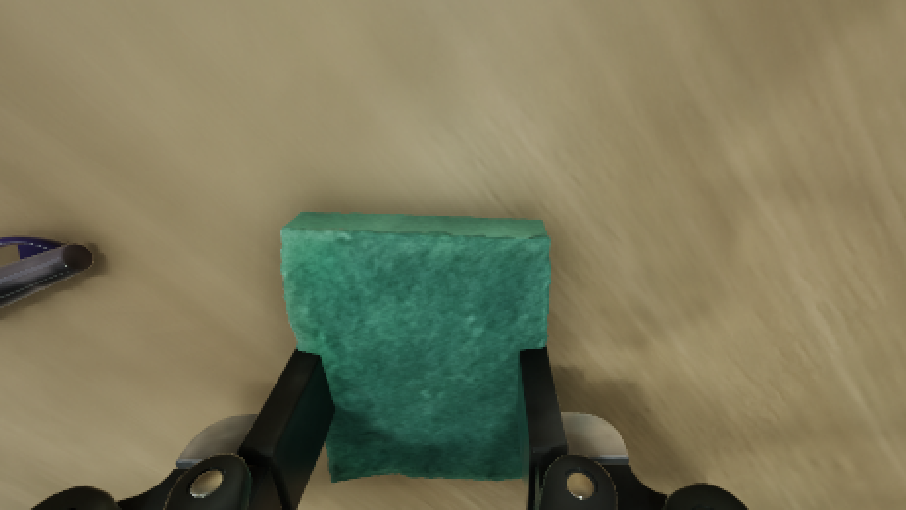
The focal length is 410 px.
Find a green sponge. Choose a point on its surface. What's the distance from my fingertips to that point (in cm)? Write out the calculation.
Where the fingertips would meet: pixel (429, 348), depth ≈ 11.6 cm
Green sponge: pixel (432, 365), depth ≈ 10.0 cm
Forward = object depth - fingertip depth = 10.0 - 11.6 = -1.6 cm
Right of the fingertips ≈ 0.3 cm
Down from the fingertips ≈ 0.0 cm
Distance = √(forward² + right² + down²) = √((-1.6)² + 0.3² + 0.0²) = 1.6 cm
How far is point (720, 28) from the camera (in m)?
0.081
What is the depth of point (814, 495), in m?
0.144
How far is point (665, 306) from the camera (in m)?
0.110
